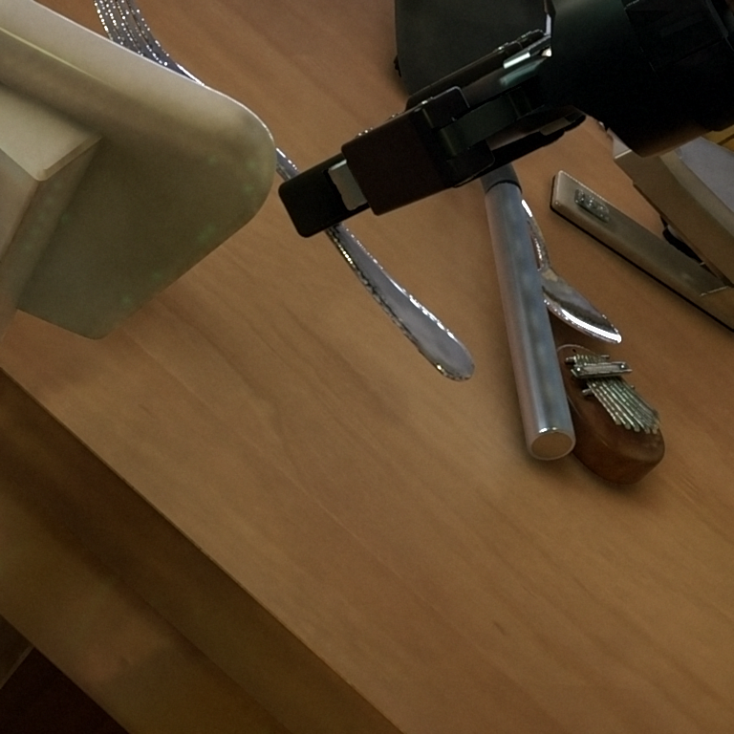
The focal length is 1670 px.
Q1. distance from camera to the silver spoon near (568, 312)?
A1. 81.9 centimeters.

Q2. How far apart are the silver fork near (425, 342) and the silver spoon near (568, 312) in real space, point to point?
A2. 23.4 centimeters.

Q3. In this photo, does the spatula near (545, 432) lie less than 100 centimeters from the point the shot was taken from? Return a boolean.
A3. True

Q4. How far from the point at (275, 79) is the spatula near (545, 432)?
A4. 23.2 centimeters.

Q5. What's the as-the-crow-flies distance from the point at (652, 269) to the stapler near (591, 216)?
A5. 4.4 centimeters.

